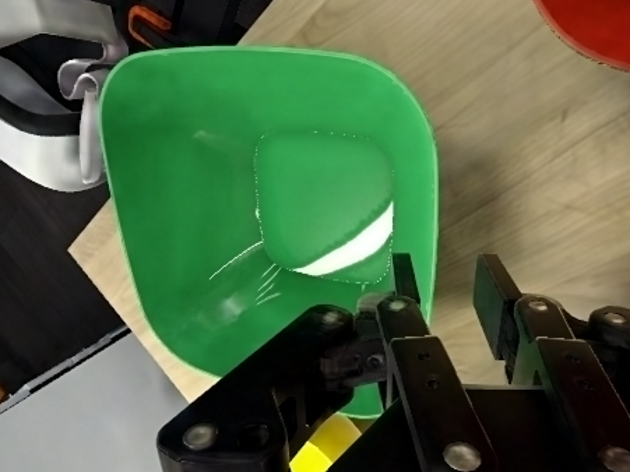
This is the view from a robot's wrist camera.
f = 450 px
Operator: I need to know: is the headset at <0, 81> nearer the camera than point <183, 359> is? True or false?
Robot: false
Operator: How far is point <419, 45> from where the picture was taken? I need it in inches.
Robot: 10.0
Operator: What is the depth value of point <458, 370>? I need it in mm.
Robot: 307
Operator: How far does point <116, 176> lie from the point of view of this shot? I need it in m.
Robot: 0.282
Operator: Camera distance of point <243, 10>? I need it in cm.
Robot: 126.9
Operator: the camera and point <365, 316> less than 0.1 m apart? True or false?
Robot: false
